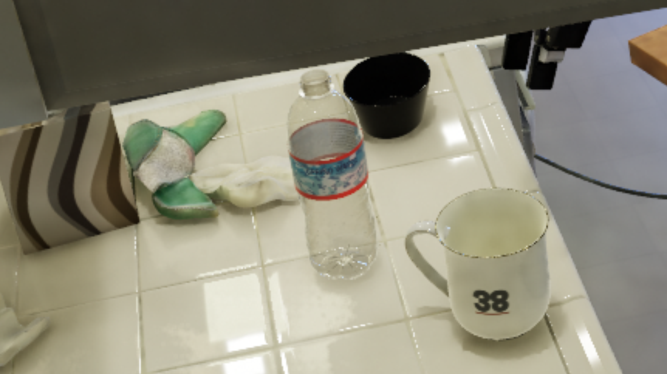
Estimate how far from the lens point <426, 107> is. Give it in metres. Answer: Approximately 1.53 m.
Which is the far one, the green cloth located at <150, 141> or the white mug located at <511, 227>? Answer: The green cloth.
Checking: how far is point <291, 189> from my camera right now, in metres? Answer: Approximately 1.43 m.
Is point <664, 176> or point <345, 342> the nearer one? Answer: Point <345, 342>.
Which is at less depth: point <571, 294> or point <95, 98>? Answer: Point <95, 98>.
